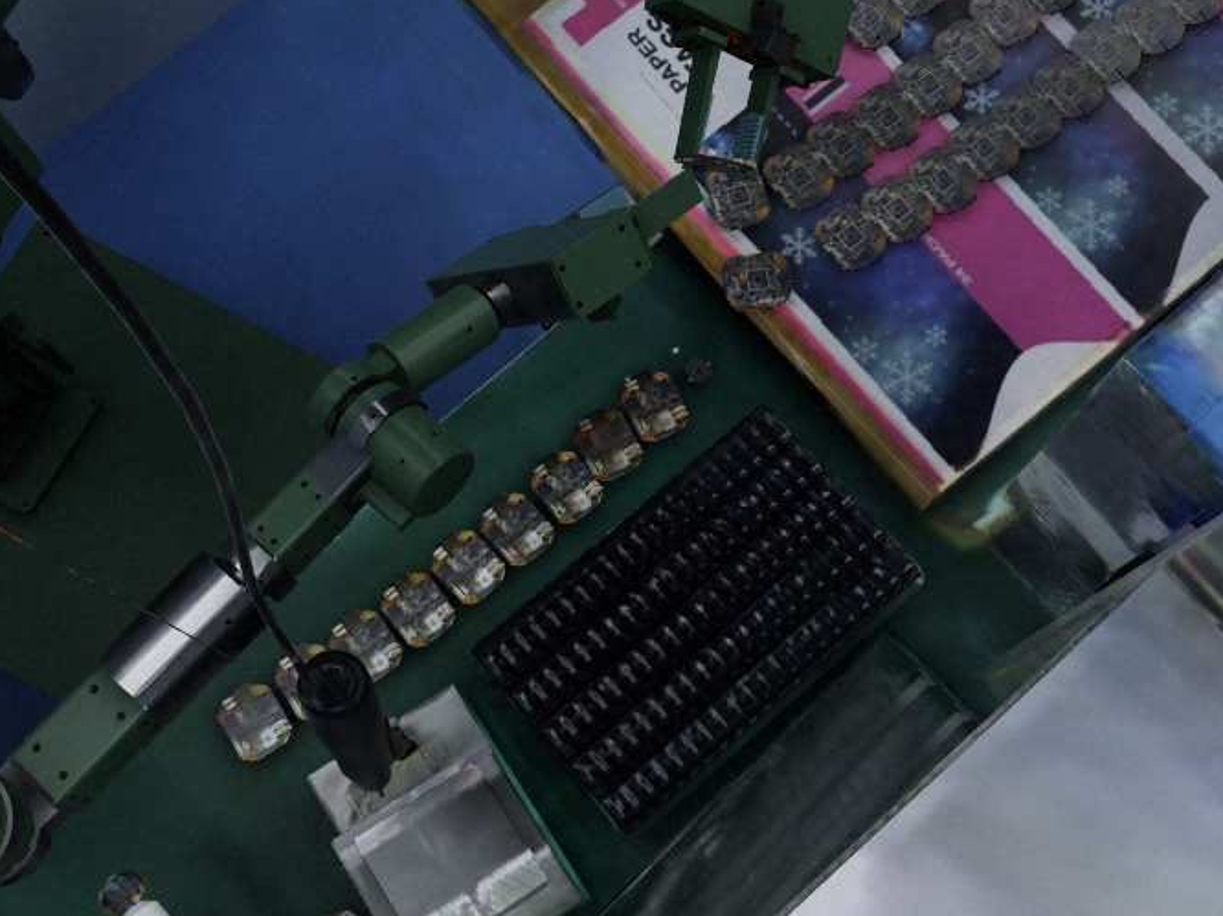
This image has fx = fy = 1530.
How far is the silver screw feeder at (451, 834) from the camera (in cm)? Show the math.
Actual size ≈ 13.5 cm
Endpoints: (358, 893), (523, 790)
Size in pixels = √((523 − 358)² + (893 − 790)²) = 195 px
Distance from the camera = focal length × actual size ÷ size in pixels = 1530 × 13.5 ÷ 195 = 105.9 cm
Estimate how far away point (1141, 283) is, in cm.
129.5
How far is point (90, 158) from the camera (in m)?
2.23
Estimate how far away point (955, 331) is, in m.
1.29
